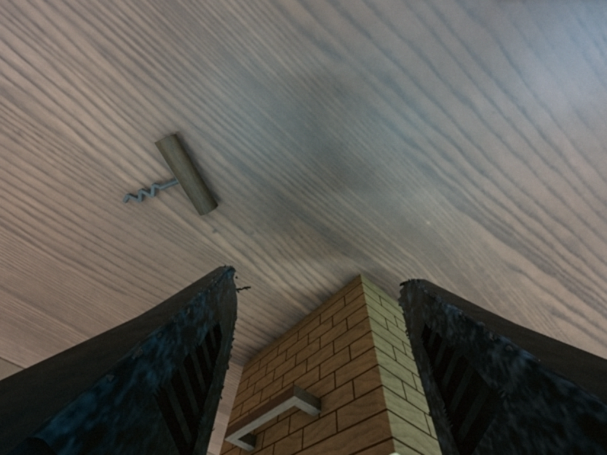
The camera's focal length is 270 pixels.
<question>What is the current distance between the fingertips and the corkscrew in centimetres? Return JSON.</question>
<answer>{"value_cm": 16}</answer>
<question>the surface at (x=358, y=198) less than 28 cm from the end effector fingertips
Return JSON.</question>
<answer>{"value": true}</answer>
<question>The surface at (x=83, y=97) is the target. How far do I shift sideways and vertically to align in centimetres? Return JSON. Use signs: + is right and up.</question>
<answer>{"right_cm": -16, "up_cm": 5}</answer>
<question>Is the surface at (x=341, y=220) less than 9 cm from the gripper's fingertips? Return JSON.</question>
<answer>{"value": false}</answer>
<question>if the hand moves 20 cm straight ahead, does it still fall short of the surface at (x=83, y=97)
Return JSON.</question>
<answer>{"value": false}</answer>
